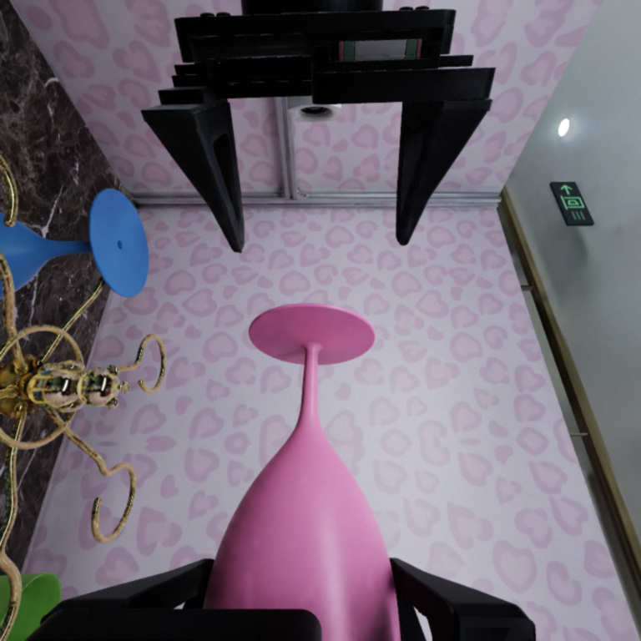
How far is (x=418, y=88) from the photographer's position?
0.135 m

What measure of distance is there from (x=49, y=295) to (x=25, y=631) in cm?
44.9

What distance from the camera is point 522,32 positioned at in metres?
0.622

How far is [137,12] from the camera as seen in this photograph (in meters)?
0.586

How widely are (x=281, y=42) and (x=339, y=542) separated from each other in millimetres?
187

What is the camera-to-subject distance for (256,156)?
0.823m

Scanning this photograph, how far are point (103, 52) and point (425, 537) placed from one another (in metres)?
1.030

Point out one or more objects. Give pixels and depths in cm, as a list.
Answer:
- pink wine glass [320, 562]: 12.3 cm
- blue wine glass [129, 244]: 26.2 cm
- gold wine glass rack [27, 382]: 18.9 cm

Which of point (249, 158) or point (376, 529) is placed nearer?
point (376, 529)

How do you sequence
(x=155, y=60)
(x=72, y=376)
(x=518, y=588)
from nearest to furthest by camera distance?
(x=72, y=376) → (x=518, y=588) → (x=155, y=60)

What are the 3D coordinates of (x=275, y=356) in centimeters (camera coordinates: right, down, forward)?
(-3.0, 2.4, 22.9)

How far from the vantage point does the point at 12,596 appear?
16.4 centimetres

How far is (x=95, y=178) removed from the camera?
708 millimetres

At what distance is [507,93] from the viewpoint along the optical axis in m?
0.711

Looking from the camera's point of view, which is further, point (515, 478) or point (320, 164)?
point (320, 164)

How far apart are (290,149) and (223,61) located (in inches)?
25.26

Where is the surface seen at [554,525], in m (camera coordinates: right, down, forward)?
(0.406, 0.355, 0.606)

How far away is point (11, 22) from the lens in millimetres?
515
